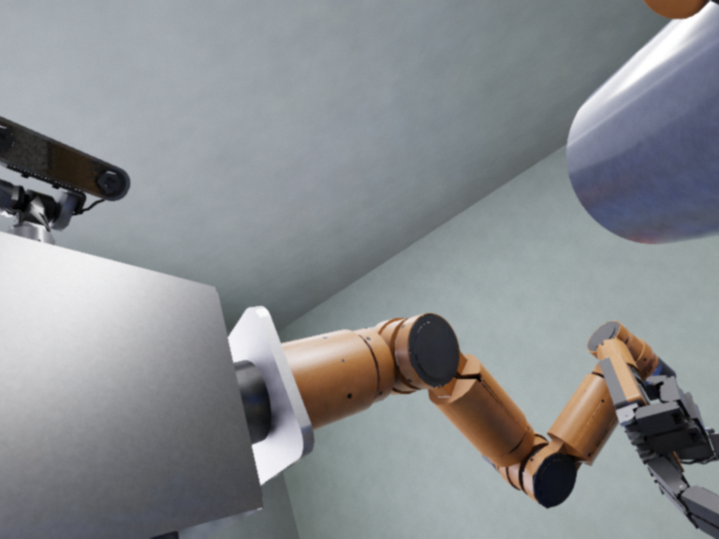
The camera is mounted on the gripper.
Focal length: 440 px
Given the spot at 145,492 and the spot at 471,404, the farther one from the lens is the spot at 471,404.
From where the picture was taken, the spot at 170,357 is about 46 cm away.
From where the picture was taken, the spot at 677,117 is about 11 cm away.
